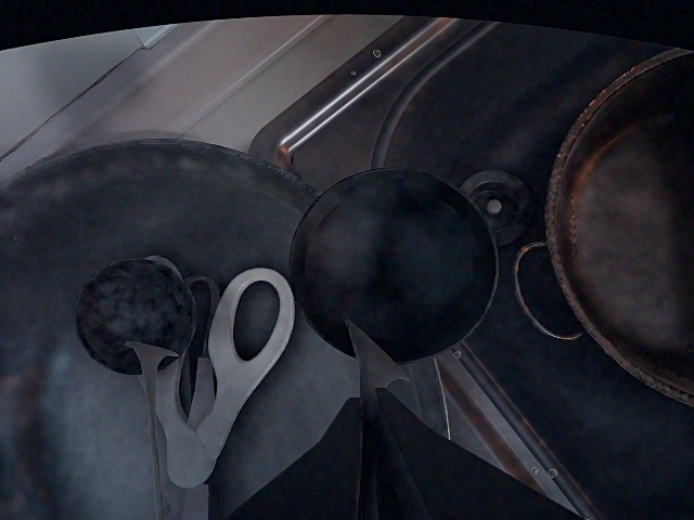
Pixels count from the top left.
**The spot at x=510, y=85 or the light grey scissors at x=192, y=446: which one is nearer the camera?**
The light grey scissors at x=192, y=446 is closer to the camera.

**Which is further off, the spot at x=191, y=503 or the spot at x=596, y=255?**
The spot at x=596, y=255, it's more distant.

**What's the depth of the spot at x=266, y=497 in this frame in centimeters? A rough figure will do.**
About 7 centimetres.

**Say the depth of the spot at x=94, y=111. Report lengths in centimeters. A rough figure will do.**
The depth is 28 centimetres.

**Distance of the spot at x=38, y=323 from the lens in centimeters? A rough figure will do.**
It's roughly 30 centimetres from the lens.

